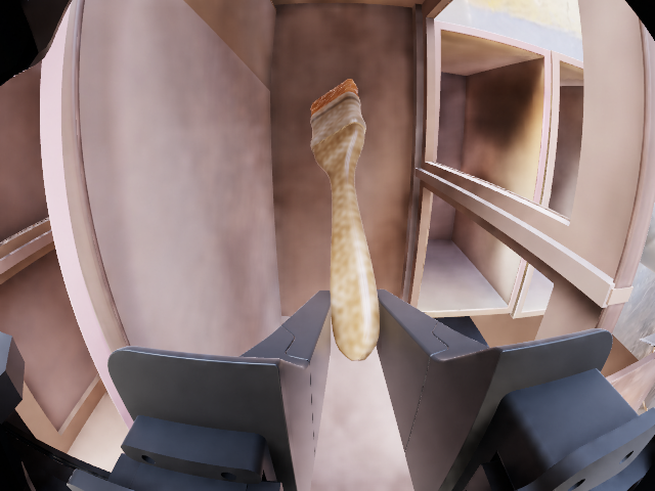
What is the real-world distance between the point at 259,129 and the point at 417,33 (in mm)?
132

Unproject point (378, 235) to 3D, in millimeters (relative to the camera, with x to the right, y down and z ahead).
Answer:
(40, -8, 244)

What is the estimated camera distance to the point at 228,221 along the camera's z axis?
5.05 inches

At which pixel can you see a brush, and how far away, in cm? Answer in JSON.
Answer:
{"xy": [359, 297], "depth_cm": 9.6}

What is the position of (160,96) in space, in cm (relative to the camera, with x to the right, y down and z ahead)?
(-4.3, -3.8, 6.5)

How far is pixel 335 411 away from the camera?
0.567 feet

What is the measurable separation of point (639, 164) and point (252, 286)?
0.17 meters

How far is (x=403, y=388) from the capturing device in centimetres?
7.4

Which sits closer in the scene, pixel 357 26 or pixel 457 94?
pixel 357 26

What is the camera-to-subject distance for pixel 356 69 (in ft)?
0.65

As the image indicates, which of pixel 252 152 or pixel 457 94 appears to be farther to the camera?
pixel 457 94

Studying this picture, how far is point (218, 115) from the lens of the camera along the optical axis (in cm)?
10.9

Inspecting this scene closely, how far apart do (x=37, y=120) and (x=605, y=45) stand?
254 millimetres

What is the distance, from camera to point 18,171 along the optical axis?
0.11 m

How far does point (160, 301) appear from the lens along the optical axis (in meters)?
0.07

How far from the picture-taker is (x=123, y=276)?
55 millimetres

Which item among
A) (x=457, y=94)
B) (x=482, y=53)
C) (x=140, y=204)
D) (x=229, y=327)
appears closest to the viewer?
(x=140, y=204)

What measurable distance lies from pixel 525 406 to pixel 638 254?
0.155 feet
